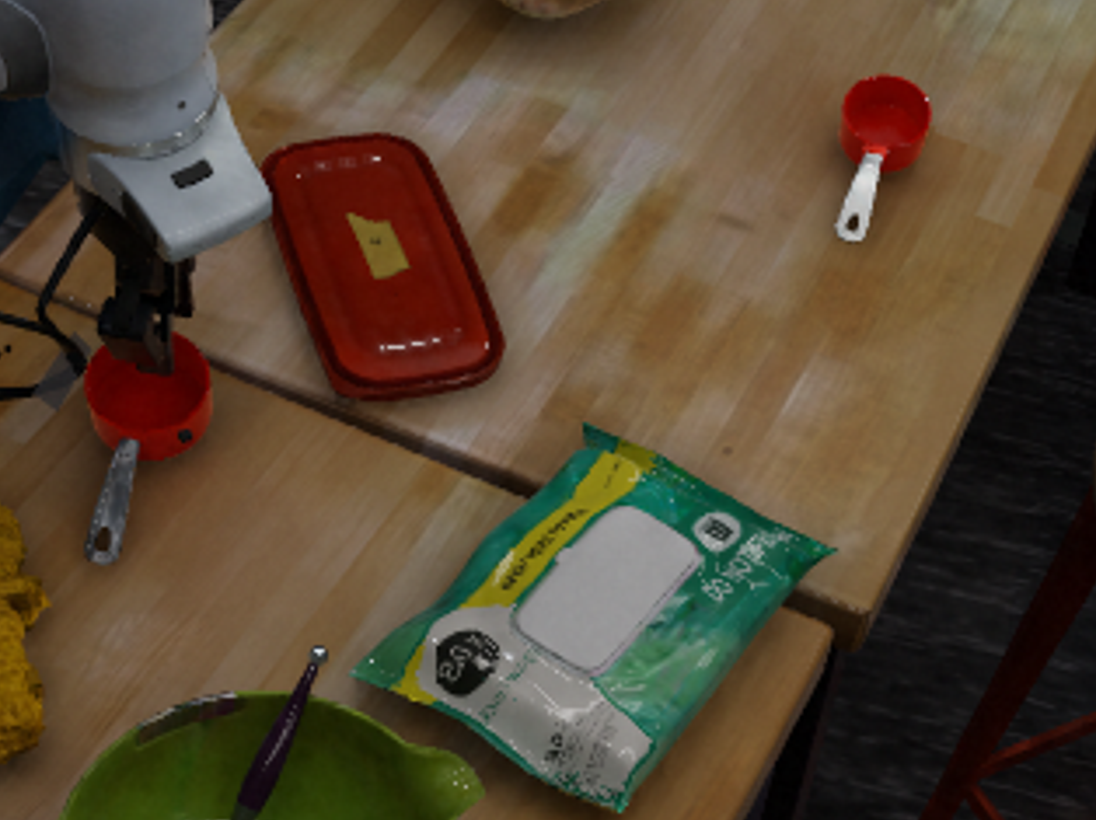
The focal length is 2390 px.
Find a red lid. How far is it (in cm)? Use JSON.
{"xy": [389, 291], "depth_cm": 150.8}
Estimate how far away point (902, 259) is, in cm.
159.7
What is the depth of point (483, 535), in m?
1.396
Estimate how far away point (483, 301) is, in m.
1.521
